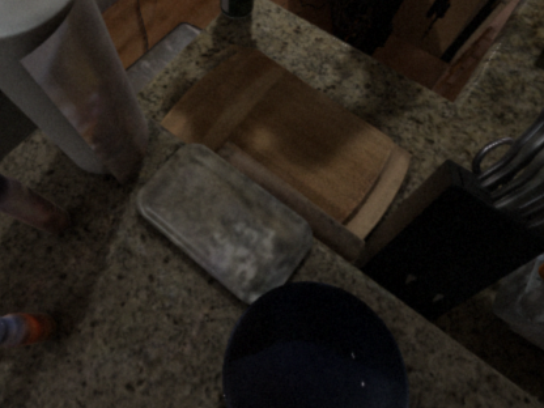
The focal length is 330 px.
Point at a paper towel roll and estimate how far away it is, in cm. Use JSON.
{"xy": [58, 52], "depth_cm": 28.8}
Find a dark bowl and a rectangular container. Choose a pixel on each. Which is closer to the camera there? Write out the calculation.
Dark bowl: pixel (319, 396), depth: about 42.0 cm
Rectangular container: pixel (216, 196), depth: about 51.5 cm
Compare the depths: 42.0 < 51.5
Closer: dark bowl
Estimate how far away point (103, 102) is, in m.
0.376
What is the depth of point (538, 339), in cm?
50.9
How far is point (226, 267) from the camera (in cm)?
47.7
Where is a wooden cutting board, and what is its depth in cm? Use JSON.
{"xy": [400, 166], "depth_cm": 64.1}
